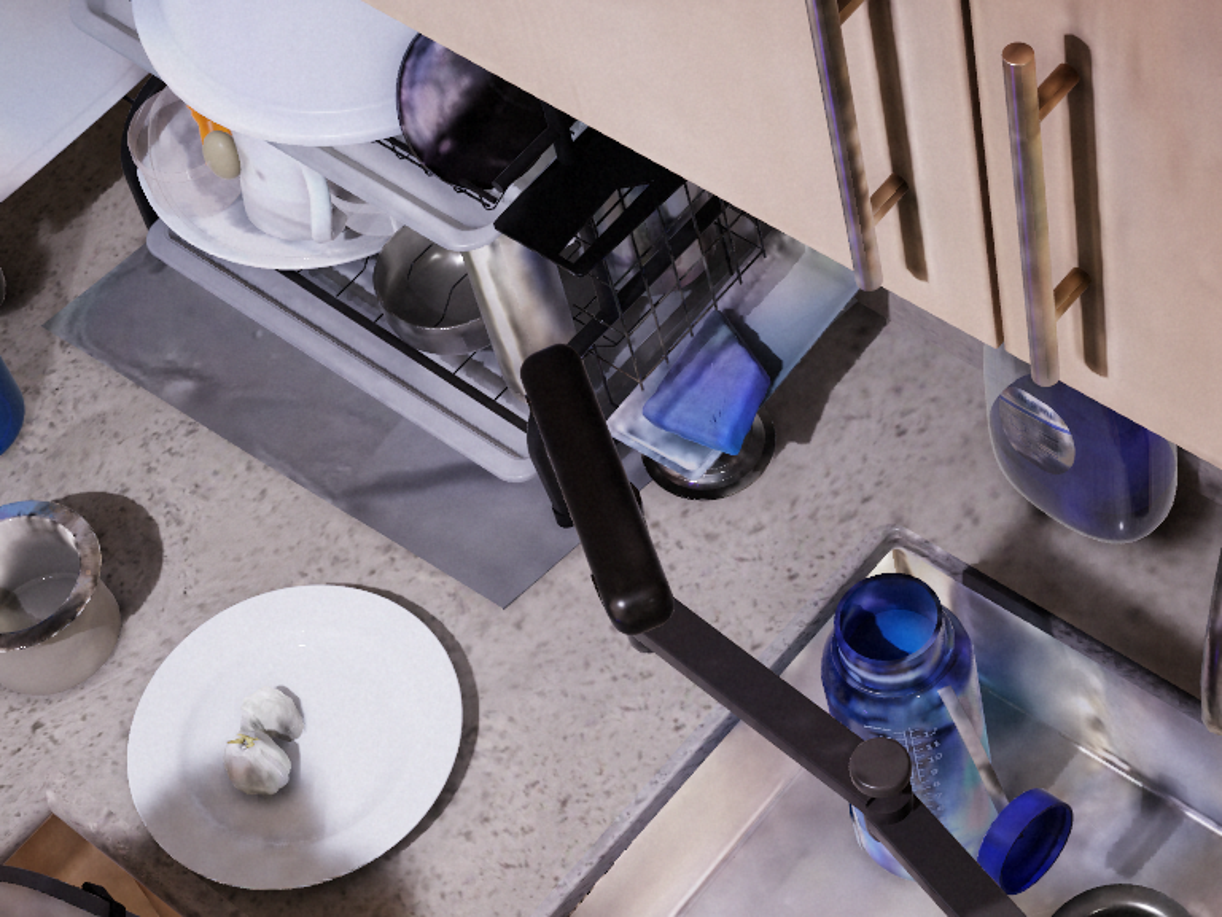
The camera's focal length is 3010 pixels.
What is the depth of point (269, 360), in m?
2.127
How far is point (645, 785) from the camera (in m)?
1.890
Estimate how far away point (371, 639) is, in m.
1.966
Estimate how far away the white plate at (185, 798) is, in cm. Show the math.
True span ≈ 22.0 cm
Edges: (174, 857), (416, 616)
Span in pixels = √((416 - 174)² + (857 - 616)²) = 342 px
Distance = focal length · true span / span in pixels = 3010 · 22.0 / 342 = 193.6 cm
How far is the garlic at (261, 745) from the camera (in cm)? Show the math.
True span ≈ 7.4 cm
Edges: (247, 794), (278, 689)
Span in pixels = √((278 - 247)² + (794 - 689)²) = 109 px
Distance = focal length · true span / span in pixels = 3010 · 7.4 / 109 = 204.3 cm
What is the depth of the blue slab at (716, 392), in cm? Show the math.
True span ≈ 7.4 cm
Edges: (684, 438), (749, 347)
Span in pixels = √((749 - 684)² + (438 - 347)²) = 112 px
Distance = focal length · true span / span in pixels = 3010 · 7.4 / 112 = 198.9 cm
